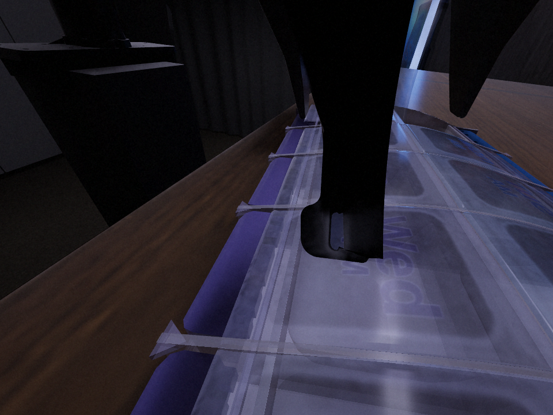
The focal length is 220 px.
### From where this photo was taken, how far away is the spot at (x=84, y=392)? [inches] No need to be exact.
2 in

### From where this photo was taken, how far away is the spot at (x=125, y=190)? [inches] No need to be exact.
16 in

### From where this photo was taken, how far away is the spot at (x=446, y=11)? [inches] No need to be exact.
44 in

